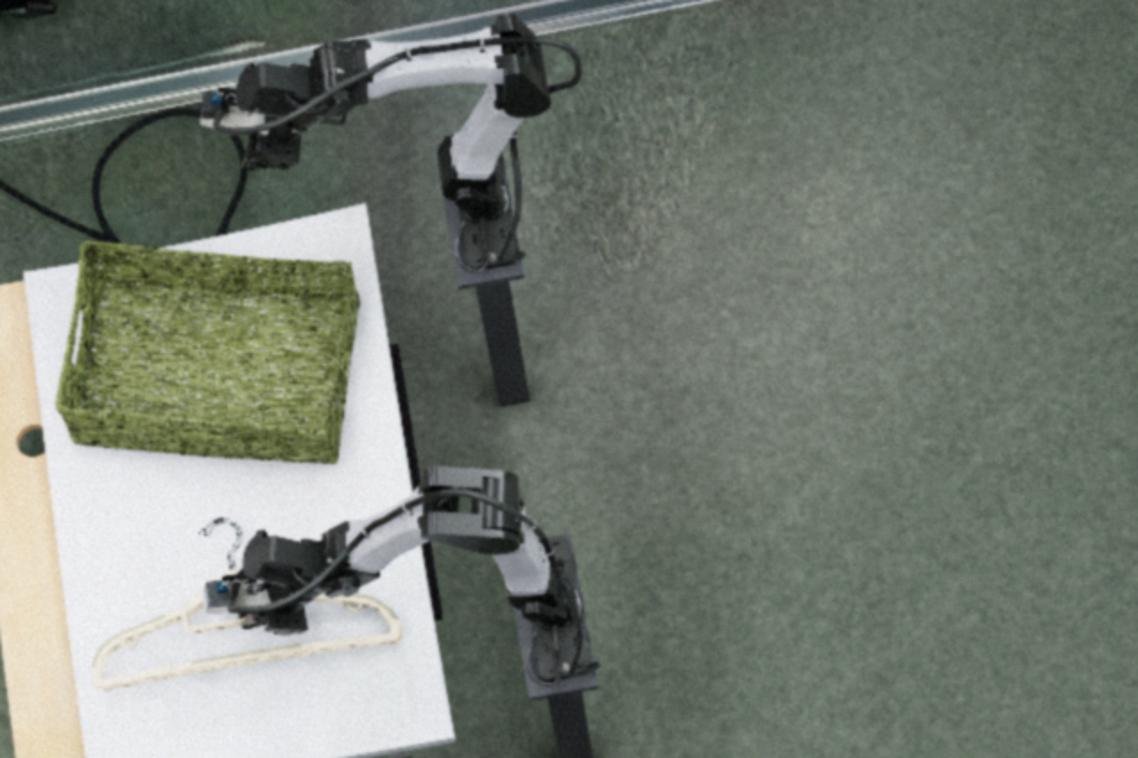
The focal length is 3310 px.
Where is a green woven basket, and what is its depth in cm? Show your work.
Position in the image: (140, 434)
Opposite edges: (66, 342), (350, 365)
Size in pixels = √((350 − 66)² + (365 − 342)²) = 285 px
True size ≈ 39.6 cm
Distance = focal length × true size ÷ size in pixels = 3310 × 39.6 ÷ 285 = 459.9 cm
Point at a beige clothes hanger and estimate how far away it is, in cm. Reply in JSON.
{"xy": [393, 619], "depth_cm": 450.2}
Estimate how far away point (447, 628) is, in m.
5.21
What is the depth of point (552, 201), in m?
5.45
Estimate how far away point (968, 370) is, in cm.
529.4
